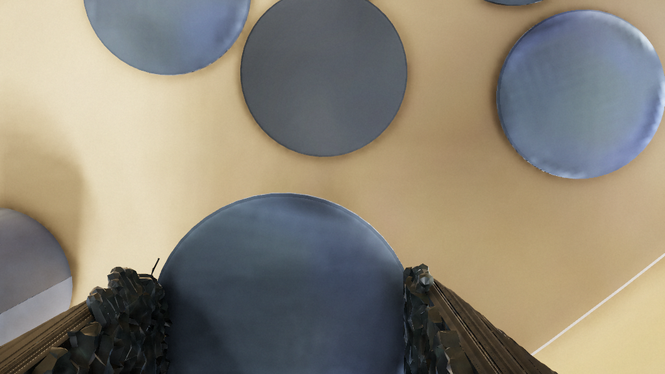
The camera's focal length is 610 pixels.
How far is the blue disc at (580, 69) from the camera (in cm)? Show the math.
Actual span ≈ 4.0 cm
Edge pixels: (580, 9), (580, 178)
Span in pixels = 178 − 9 = 169 px
Distance = focal length × actual span ÷ span in pixels = 610 × 4.0 ÷ 169 = 14.4 cm
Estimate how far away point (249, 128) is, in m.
0.15
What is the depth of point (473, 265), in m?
0.15
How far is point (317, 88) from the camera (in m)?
0.15
